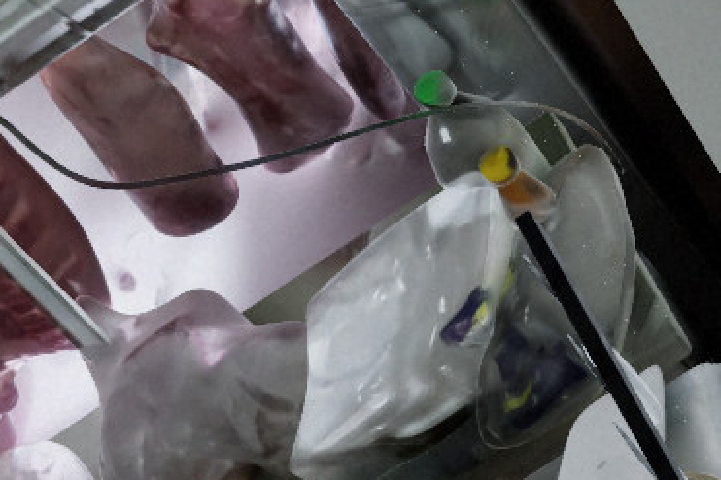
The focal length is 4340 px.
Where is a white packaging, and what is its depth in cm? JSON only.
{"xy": [356, 420], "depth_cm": 407.1}
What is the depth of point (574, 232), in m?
4.102
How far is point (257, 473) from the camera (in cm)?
419.4
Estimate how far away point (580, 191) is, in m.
4.131
